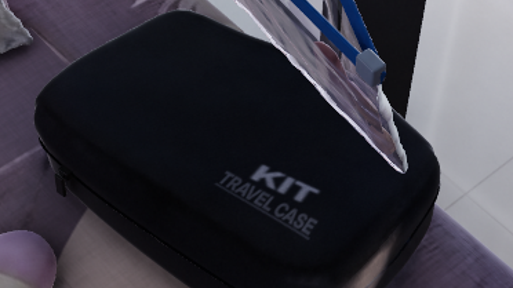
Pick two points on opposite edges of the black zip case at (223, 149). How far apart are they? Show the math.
Real size ≈ 26.6 cm
Edge pixels: (87, 52), (397, 274)
Size in the image = √((397 − 87)² + (274 − 52)²) = 381 px
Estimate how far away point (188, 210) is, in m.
0.669
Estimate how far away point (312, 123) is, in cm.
71.9
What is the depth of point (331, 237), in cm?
65.3
